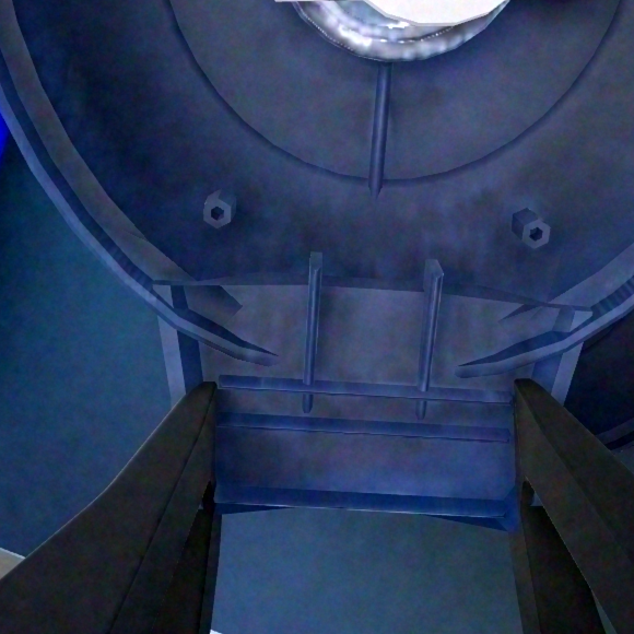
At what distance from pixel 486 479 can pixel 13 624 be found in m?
0.068

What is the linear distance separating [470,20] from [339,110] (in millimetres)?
22

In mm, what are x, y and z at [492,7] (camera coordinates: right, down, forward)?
(21, -38, 101)

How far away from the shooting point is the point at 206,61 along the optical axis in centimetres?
11.6

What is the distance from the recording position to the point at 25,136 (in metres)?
0.102

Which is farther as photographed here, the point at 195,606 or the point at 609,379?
the point at 609,379

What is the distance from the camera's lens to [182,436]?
3.93 inches

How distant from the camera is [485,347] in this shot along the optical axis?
11.6 cm

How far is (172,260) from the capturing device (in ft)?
0.367

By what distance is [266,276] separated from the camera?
0.117m

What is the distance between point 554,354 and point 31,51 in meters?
0.077

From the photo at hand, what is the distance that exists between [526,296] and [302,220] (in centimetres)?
3.3

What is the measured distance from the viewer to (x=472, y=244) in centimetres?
12.0

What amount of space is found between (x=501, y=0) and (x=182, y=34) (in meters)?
0.043

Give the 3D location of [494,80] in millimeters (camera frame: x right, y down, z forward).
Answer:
(25, -33, 117)

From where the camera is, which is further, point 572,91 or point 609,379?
point 609,379

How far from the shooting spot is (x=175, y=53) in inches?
4.50

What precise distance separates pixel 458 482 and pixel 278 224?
0.044 metres

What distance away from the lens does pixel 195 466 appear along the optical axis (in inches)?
3.90

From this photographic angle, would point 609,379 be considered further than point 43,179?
Yes

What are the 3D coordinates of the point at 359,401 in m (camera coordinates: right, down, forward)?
(0.006, 0.012, 0.117)
